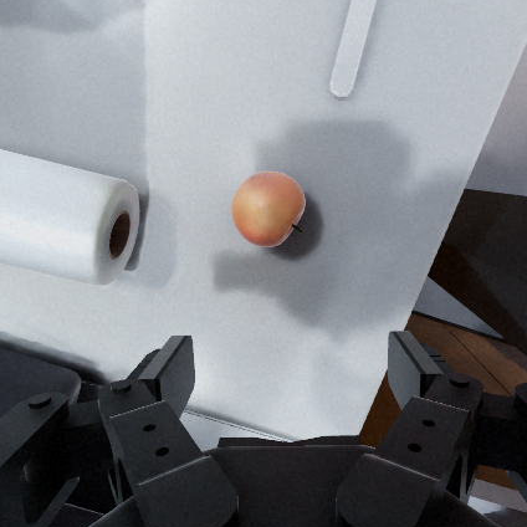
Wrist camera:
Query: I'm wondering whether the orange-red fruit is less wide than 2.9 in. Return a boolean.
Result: True
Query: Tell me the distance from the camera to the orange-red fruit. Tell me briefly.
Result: The orange-red fruit is at a depth of 8.9 in.
